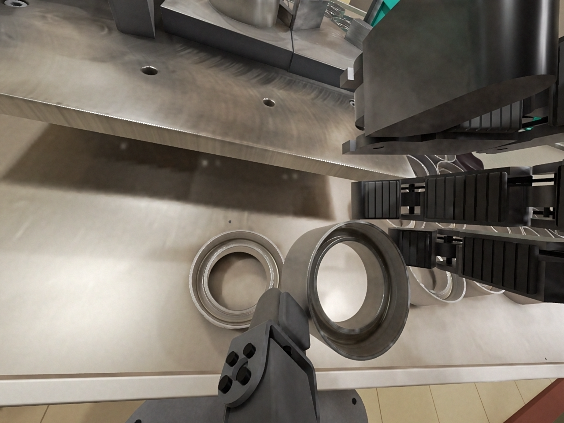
Could you estimate how much farther the metal ring at x=382, y=306 is from the camera than the surface at x=491, y=206, in cm? Round it. 3 cm
Q: distance between the metal ring at x=382, y=306 and the surface at x=82, y=196, in cm? Round it. 25 cm
The surface at x=82, y=196: more than 30 cm from the lens or not? no
Please report the distance between the lens and the surface at x=124, y=136. Give it in cm. Round it. 13 cm
the depth at the surface at x=122, y=337, in cm? Round it. 13 cm
